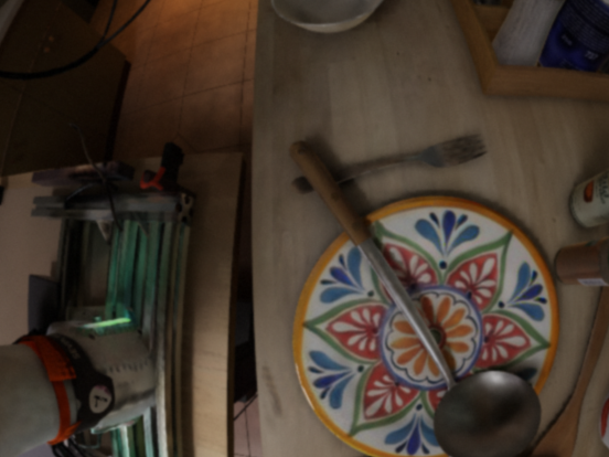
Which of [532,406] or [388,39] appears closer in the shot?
[532,406]

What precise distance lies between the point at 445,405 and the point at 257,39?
0.48 meters

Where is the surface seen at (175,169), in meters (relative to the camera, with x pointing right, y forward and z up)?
(-0.183, 0.424, 0.084)

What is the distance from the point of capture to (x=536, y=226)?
26.8 cm

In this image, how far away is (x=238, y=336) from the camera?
1084 millimetres

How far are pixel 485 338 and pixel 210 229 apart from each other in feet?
1.17

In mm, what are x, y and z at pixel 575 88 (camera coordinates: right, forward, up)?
(314, 248, 158)

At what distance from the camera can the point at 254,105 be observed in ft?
1.18

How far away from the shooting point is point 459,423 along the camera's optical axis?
237 millimetres

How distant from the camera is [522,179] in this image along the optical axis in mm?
277

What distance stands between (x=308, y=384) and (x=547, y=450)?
0.943 feet

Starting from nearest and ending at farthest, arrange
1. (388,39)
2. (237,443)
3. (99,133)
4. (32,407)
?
(32,407)
(388,39)
(237,443)
(99,133)

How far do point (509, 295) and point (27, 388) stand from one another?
0.46 meters

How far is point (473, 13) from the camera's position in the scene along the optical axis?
10.27 inches

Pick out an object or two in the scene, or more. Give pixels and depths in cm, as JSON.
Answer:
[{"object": "spice jar", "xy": [581, 267], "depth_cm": 20.3}, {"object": "ladle", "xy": [476, 415], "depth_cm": 23.9}, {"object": "wooden utensil", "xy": [558, 454], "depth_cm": 21.0}, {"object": "wooden condiment tray", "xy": [565, 83], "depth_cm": 24.3}, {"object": "fork", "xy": [430, 157], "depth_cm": 30.0}]

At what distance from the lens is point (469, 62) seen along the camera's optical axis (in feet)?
1.01

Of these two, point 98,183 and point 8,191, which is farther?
point 8,191

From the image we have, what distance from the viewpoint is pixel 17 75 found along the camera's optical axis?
18.5cm
